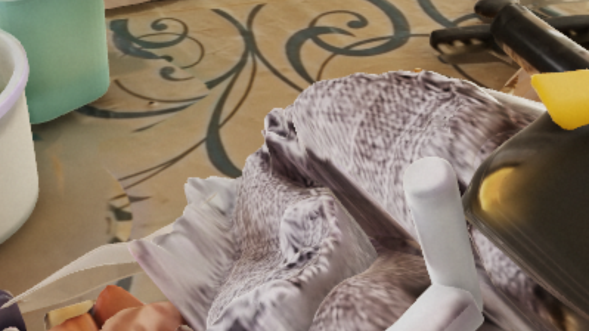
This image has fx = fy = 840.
**Depth reading at the spot at pixel (541, 296) (cm)?**
34 centimetres.

**does the spot at pixel (208, 268) sit closer to the lens than the spot at pixel (563, 64) does
Answer yes or no.**
Yes.

**Checking: how far is the spot at pixel (399, 138) from my camera right now (cm)?**
39 centimetres.

**Judging from the image, how far is the spot at pixel (365, 139) from the spot at pixel (399, 138) (cm)?**
2 centimetres.

**What's the distance to the spot at pixel (295, 179) from the camera position (cm)?**
45 centimetres.

